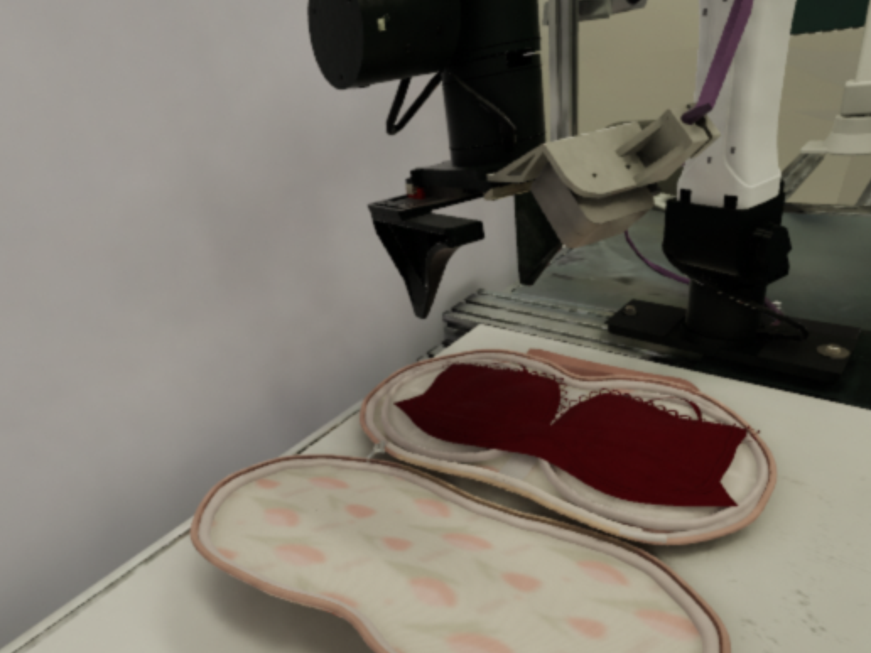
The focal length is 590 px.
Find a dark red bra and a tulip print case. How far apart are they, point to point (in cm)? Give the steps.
Dark red bra: at (655, 447), depth ≈ 44.6 cm
Tulip print case: at (370, 528), depth ≈ 40.3 cm
Offset in the image plane ≈ 22.1 cm
Depth offset = 44.6 - 40.3 = 4.3 cm
Total distance = √(offset in the image plane² + depth offset²) = √(22.1² + 4.3²) = 22.5 cm
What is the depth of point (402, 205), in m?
0.364
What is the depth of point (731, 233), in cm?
48.7
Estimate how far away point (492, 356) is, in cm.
62.1
